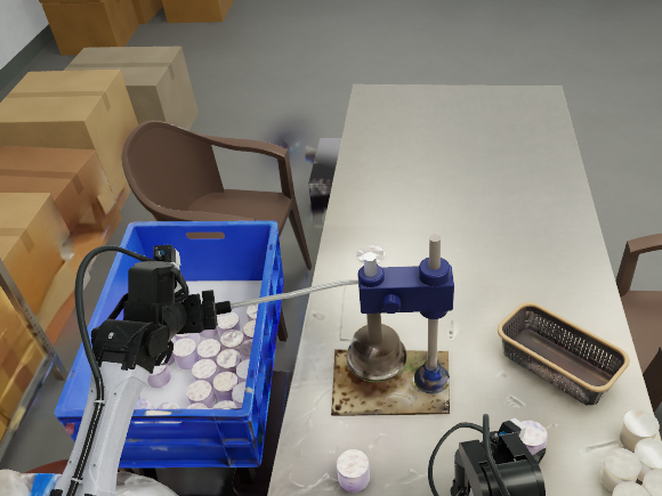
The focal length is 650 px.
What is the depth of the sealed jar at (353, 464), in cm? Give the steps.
True size ≈ 8.2 cm
Edge pixels: (353, 449), (353, 492)
Apparent size = 492 - 449 = 43 px
Depth = focal length * true size / apparent size = 650 * 8.2 / 43 = 124.0 cm
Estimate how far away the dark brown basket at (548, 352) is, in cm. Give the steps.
True size ≈ 27.4 cm
Edge pixels: (505, 317), (613, 383)
Apparent size = sqrt((613 - 505)^2 + (383 - 317)^2) = 127 px
Depth = focal length * true size / apparent size = 650 * 27.4 / 127 = 140.2 cm
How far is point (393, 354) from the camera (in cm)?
135.8
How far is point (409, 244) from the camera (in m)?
1.831
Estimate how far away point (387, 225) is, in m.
1.896
